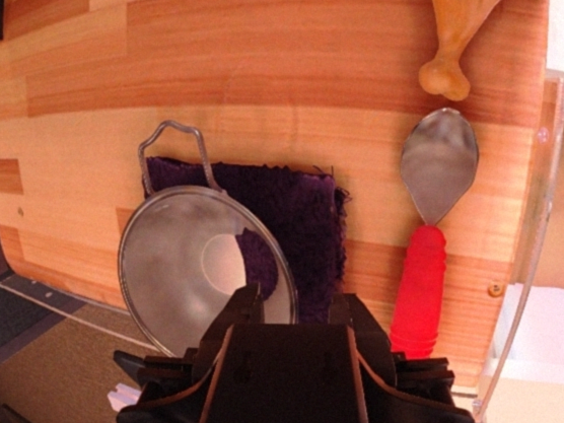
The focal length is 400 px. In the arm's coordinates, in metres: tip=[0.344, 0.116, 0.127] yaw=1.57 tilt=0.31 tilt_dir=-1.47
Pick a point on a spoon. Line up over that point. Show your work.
Spoon: at (438, 177)
Spot straight below the gripper: (318, 280)
Gap right in the image ≈ 0.048 m
Gap up in the image ≈ 0.051 m
Image right, in the arm's axes = (cos(yaw), sin(yaw)) = (cos(1.57), sin(1.57)) = (0.001, 1.000)
Image up, in the arm's axes = (-sin(yaw), cos(yaw)) = (-1.000, 0.001)
Move = gap right × image right + gap up × image up = 0.048 × (0.001, 1.000) + 0.051 × (-1.000, 0.001) = (-0.051, 0.048) m
New position = tip + move = (0.344, 0.116) + (-0.051, 0.048) = (0.293, 0.164) m
Length of the move = √((-0.051)² + 0.048²) = 0.070 m
Lined up before the move (within 0.02 m)? 0.070 ≥ 0.02, so no
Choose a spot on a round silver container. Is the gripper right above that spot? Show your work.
Round silver container: at (189, 273)
Spot straight below the gripper: (318, 280)
Gap right in the image ≈ -0.073 m
Gap up in the image ≈ -0.009 m
Image right, in the arm's axes = (cos(yaw), sin(yaw)) = (cos(1.57), sin(1.57)) = (0.001, 1.000)
Image up, in the arm's axes = (-sin(yaw), cos(yaw)) = (-1.000, 0.001)
Move = gap right × image right + gap up × image up = -0.073 × (0.001, 1.000) + (-0.009) × (-1.000, 0.001) = (0.009, -0.073) m
New position = tip + move = (0.344, 0.116) + (0.009, -0.073) = (0.353, 0.043) m
Length of the move = √(0.009² + (-0.073)²) = 0.074 m
Lined up (within 0.02 m)? 0.074 ≥ 0.02, so no
